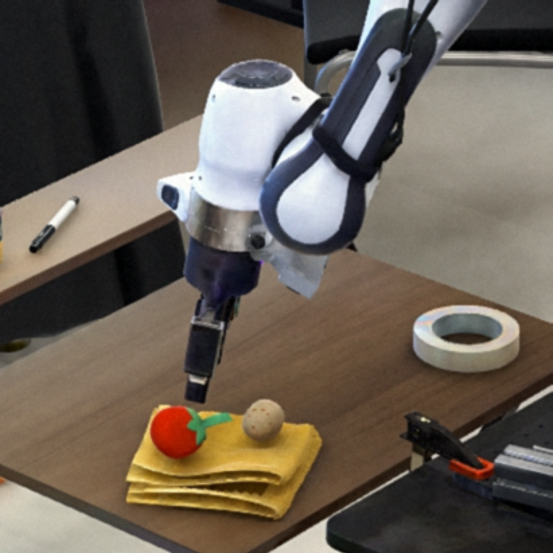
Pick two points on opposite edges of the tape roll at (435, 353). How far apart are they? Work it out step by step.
True size ≈ 11.4 cm
Opposite edges: (413, 339), (519, 339)
Size in pixels = 519 - 413 = 106 px
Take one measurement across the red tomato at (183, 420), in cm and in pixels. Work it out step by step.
True size ≈ 4.9 cm
Opposite edges: (171, 406), (202, 442)
Size in pixels = √((202 - 171)² + (442 - 406)²) = 48 px
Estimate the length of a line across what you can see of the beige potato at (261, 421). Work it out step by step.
True size ≈ 4.7 cm
Opposite edges: (247, 436), (278, 405)
Size in pixels = √((278 - 247)² + (436 - 405)²) = 44 px
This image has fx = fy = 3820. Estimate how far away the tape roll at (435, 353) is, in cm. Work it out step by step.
Distance = focal length × true size / size in pixels = 3820 × 11.4 / 106 = 410.8 cm
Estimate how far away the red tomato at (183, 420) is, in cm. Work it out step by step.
Distance = focal length × true size / size in pixels = 3820 × 4.9 / 48 = 390.0 cm
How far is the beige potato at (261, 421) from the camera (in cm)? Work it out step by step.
Distance = focal length × true size / size in pixels = 3820 × 4.7 / 44 = 408.0 cm
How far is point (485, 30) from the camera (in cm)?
556.4
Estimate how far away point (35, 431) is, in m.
3.987
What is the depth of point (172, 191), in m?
3.773
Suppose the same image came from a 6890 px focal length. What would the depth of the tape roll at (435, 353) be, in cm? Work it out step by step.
Distance = focal length × true size / size in pixels = 6890 × 11.4 / 106 = 741.0 cm
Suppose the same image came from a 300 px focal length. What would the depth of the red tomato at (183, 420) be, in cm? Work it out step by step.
Distance = focal length × true size / size in pixels = 300 × 4.9 / 48 = 30.6 cm
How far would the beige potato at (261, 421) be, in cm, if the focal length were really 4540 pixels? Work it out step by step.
Distance = focal length × true size / size in pixels = 4540 × 4.7 / 44 = 485.0 cm
